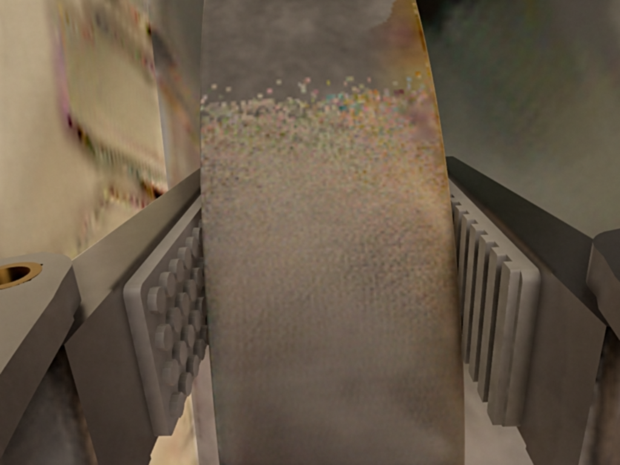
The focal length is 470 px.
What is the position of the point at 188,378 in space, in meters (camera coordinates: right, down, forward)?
(-0.017, 0.020, 0.065)

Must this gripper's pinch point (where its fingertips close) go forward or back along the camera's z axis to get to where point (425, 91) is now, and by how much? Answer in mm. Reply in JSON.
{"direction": "back", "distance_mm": 27}

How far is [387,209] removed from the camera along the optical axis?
0.073 meters

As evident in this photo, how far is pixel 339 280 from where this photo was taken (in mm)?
72

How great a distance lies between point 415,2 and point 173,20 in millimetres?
89

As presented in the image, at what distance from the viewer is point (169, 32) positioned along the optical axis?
0.483ft

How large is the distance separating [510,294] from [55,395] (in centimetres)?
4.7

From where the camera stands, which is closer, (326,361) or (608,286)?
(608,286)

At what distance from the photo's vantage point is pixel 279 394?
73 mm

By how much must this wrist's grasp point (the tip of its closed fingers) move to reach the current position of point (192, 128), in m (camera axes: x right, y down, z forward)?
(-0.043, -0.031, 0.053)

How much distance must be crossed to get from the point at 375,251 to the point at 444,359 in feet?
0.065

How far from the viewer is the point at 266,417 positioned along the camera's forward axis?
2.87 inches

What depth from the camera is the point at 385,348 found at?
0.072 meters

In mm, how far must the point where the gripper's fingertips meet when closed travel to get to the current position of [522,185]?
70

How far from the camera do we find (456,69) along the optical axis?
0.434ft

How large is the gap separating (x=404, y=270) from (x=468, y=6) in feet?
0.295

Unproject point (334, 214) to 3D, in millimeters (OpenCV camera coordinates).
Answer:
(4, -3, 73)

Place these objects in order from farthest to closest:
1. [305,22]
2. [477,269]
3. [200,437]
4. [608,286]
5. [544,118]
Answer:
[200,437], [544,118], [305,22], [477,269], [608,286]

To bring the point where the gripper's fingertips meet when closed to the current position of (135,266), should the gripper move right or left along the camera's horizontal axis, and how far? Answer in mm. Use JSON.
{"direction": "left", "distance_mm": 25}

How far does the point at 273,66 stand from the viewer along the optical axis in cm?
8.0

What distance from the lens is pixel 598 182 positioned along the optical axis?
13.4 cm

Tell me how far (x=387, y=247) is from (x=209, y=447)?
0.583ft

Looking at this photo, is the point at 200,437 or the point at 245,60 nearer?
the point at 245,60

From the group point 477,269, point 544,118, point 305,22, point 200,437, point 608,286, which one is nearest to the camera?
point 608,286

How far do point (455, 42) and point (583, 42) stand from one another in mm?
32

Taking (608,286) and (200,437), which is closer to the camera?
(608,286)

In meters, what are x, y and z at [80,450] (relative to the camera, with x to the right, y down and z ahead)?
(-0.022, 0.020, 0.044)
